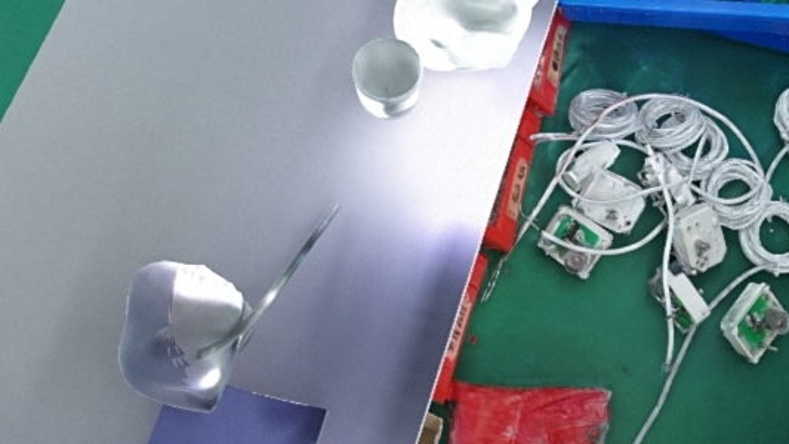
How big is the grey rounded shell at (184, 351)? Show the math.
Actual size ≈ 8.6 cm
Opposite edges: (175, 406), (200, 265)
Apparent size = sqrt((200 - 175)^2 + (406 - 265)^2) = 143 px
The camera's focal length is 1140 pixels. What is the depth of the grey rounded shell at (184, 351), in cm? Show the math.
Distance from the camera = focal length * actual size / apparent size = 1140 * 8.6 / 143 = 68.6 cm
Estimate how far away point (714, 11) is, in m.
1.211
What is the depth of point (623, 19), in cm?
127.5
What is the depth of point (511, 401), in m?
1.147
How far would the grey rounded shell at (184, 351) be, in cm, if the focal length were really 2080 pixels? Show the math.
Distance from the camera = focal length * actual size / apparent size = 2080 * 8.6 / 143 = 125.1 cm
